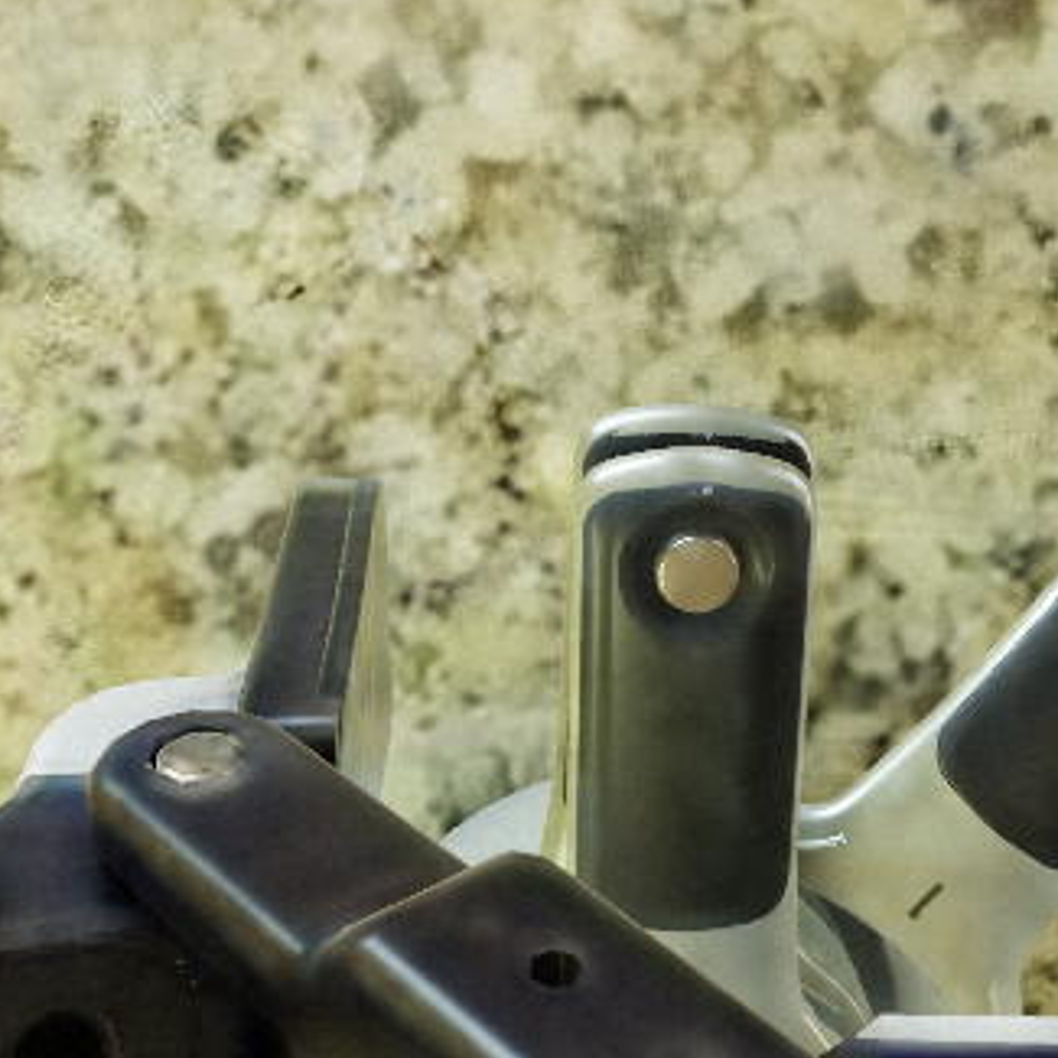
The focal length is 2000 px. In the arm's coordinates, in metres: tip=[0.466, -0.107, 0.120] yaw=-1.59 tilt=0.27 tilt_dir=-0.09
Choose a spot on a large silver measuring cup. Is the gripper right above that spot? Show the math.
Large silver measuring cup: pixel (984, 841)
Spot straight below the gripper: (764, 384)
Offset right in the picture ≈ 0.021 m
Offset up in the picture ≈ -0.047 m
Picture right, in the arm's axes = (cos(yaw), sin(yaw)) = (cos(-1.59), sin(-1.59)) = (-0.019, -1.000)
Picture up, in the arm's axes = (-sin(yaw), cos(yaw)) = (1.000, -0.019)
Move = offset right · picture right + offset up · picture up = 0.021 · (-0.019, -1.000) + (-0.047) · (1.000, -0.019) = (-0.047, -0.020) m
Target = tip + move = (0.466, -0.107) + (-0.047, -0.020) = (0.419, -0.127) m
Length of the move = √((-0.047)² + (-0.020)²) = 0.051 m
Lined up (within 0.02 m)? 0.051 ≥ 0.02, so no
